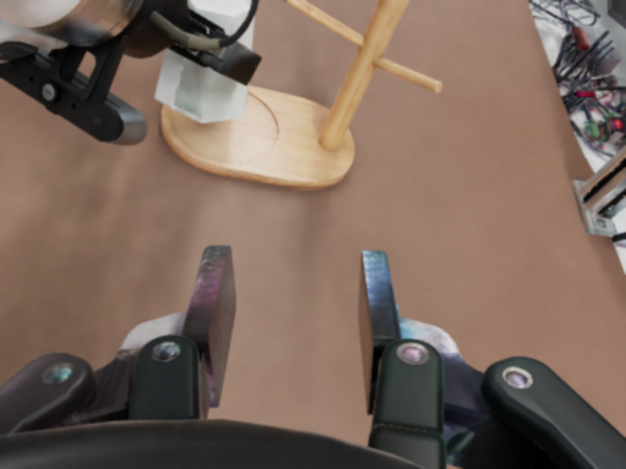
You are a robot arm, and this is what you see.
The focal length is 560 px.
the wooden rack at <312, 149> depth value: 62.7 cm
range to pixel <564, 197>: 72.8 cm
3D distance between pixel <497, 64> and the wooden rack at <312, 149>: 40.6 cm
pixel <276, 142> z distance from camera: 61.8 cm
